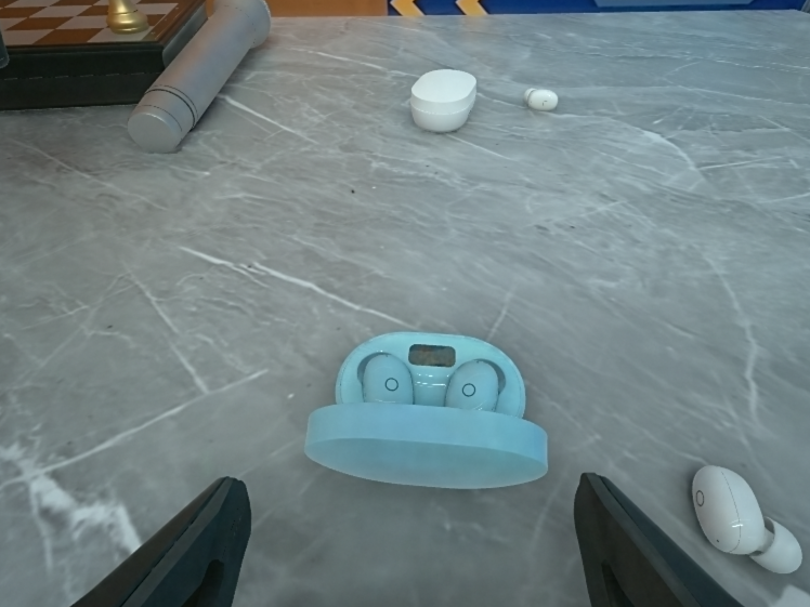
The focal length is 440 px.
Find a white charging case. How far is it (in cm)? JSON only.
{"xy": [447, 89], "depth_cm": 29.0}
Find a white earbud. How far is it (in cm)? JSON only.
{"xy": [723, 514], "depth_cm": 11.6}
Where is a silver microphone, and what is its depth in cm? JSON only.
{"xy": [249, 16], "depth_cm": 38.9}
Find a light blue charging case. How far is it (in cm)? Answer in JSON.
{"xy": [472, 462], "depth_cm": 9.4}
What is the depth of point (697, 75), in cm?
39.0
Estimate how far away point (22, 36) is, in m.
0.314
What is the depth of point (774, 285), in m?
0.199
